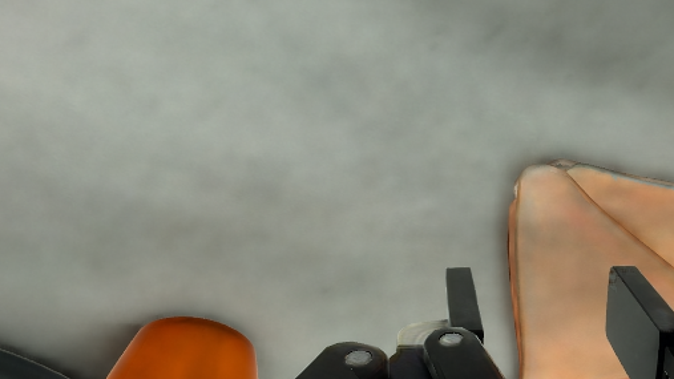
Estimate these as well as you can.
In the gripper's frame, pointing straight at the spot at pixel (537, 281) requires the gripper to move down.
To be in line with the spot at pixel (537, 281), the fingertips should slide 11 mm to the right.
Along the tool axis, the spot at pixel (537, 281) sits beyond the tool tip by 56 mm.
